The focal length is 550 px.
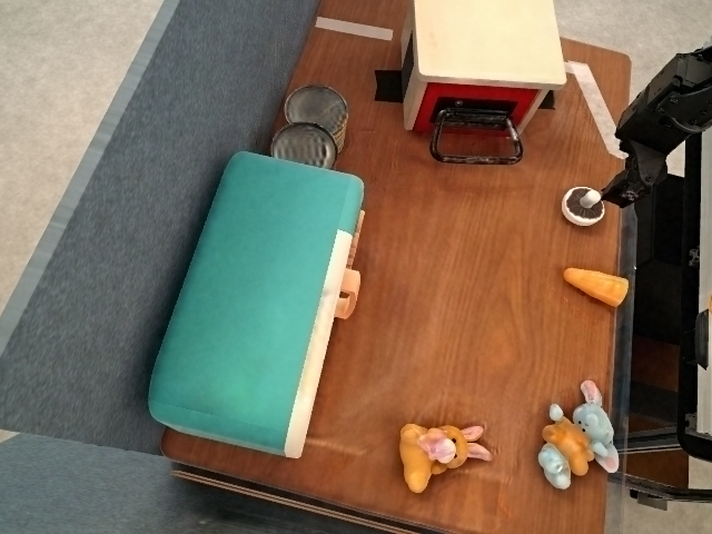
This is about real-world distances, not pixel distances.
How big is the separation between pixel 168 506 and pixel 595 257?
1.591 ft

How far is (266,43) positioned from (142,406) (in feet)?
1.074

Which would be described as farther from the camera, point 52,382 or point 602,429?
point 602,429

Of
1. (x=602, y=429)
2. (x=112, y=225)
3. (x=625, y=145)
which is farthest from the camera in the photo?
(x=625, y=145)

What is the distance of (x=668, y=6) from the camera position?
1666 mm

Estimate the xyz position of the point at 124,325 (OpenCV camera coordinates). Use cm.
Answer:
(-14.2, 3.6, 33.7)

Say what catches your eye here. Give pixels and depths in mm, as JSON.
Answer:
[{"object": "toy bunny", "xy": [427, 444], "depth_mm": 468}, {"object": "light blue plush toy", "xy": [593, 422], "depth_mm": 482}, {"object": "carrot", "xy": [597, 283], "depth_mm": 551}, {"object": "light wooden drawer box", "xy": [461, 49], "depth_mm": 541}]

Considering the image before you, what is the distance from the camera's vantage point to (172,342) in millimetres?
362

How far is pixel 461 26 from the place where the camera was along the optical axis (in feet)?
1.812

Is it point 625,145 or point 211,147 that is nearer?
point 211,147

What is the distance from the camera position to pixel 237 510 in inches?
19.42

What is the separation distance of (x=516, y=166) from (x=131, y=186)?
0.449 metres

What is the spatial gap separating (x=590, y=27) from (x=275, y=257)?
158.1 centimetres

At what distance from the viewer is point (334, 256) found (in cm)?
39.6

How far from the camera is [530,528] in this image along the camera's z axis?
1.593 ft

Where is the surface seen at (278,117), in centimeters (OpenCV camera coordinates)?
(-8.7, -16.8, 61.6)

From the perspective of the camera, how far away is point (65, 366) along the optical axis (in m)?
0.275

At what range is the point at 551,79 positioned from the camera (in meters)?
0.539
